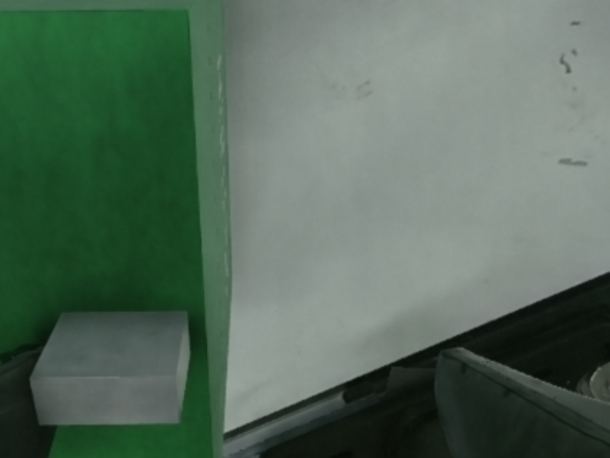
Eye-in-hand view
> Say the depth of point (18, 168).
0.12 m
> Between point (362, 364) and point (177, 22), which is at greater depth?
point (362, 364)
> For point (578, 315) and point (490, 65), whose distance to the camera is larger?
point (578, 315)
> please estimate depth for point (380, 299)
0.30 m
